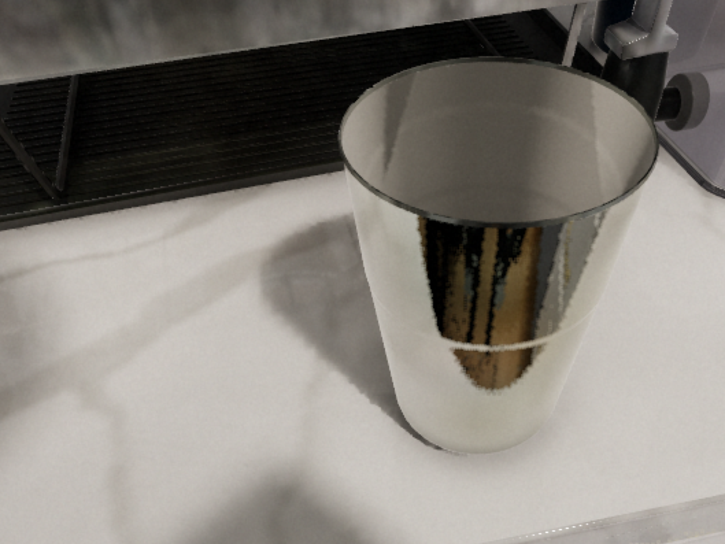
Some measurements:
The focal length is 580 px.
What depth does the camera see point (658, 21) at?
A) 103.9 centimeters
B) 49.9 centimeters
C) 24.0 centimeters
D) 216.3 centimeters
C
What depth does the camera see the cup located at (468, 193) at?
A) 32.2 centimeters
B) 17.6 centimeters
B
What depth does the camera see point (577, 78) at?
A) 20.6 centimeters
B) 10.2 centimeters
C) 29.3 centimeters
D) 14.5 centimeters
D
